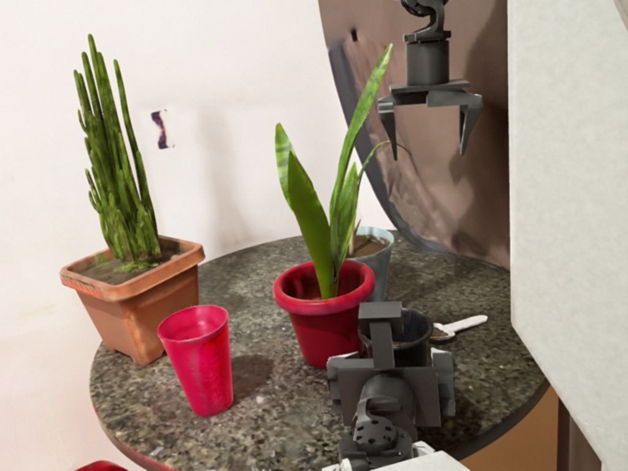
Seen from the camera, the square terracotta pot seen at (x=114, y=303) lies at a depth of 821 mm.
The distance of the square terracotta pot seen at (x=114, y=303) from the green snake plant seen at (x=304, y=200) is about 343 mm.
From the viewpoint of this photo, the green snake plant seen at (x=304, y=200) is 684 mm away.
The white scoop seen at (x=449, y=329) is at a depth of 832 mm.
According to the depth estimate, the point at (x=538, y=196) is 310 mm from the camera.
